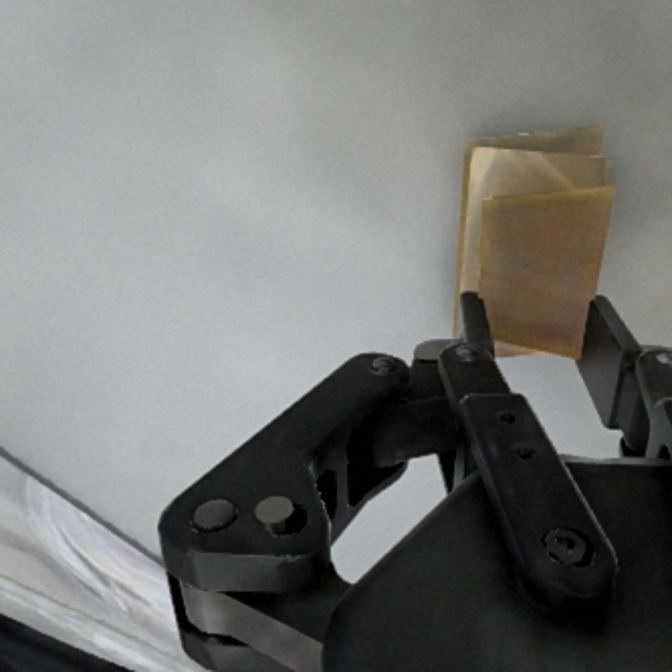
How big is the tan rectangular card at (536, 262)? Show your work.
Physical size ≈ 4.4 cm
Opposite edges: (521, 346), (549, 192)
Apparent size = sqrt((549 - 521)^2 + (346 - 192)^2) = 157 px
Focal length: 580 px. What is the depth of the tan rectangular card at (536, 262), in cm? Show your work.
Depth = focal length * physical size / apparent size = 580 * 4.4 / 157 = 16.3 cm
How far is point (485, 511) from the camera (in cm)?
8.5
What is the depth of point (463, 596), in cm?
7.2
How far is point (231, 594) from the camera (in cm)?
7.9
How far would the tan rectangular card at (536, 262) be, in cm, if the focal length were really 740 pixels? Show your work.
Depth = focal length * physical size / apparent size = 740 * 4.4 / 157 = 20.7 cm
